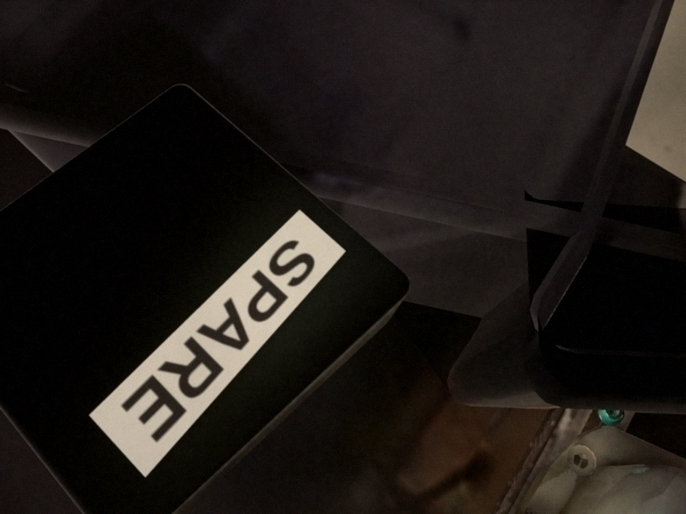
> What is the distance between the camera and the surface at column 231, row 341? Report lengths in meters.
0.23
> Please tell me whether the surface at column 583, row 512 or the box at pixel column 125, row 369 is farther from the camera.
surface at column 583, row 512
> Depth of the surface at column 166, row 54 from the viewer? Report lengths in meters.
0.34
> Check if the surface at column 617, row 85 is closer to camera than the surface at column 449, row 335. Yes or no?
Yes
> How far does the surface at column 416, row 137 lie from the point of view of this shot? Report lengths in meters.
0.33
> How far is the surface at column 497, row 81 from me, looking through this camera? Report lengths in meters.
0.35
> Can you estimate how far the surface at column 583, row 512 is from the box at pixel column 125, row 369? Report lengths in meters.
0.26
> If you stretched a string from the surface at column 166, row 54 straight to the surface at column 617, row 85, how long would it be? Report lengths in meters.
0.23
